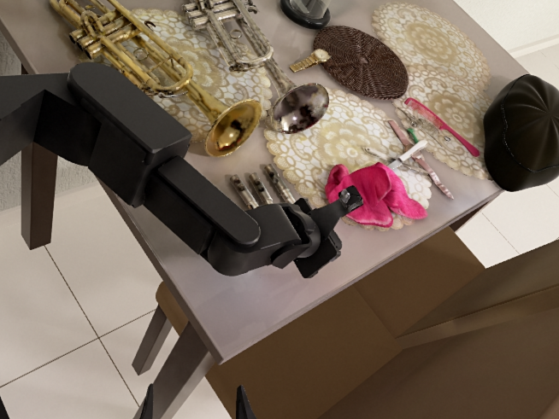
Input: closer one? the glass dome at (317, 25) / the silver trumpet at (314, 106)
Output: Between the glass dome at (317, 25) and the silver trumpet at (314, 106), the one more in the foreground is the silver trumpet.
Input: Tell me how far into the scene the spot at (342, 277) sits, measured from the camera.
Output: Measured from the camera, the spot at (342, 277) is 90.0 cm away.
Input: Find the depth of the pink cloth at (392, 194).
Output: The z-distance from the camera to the pink cloth at (392, 194) is 102.4 cm.
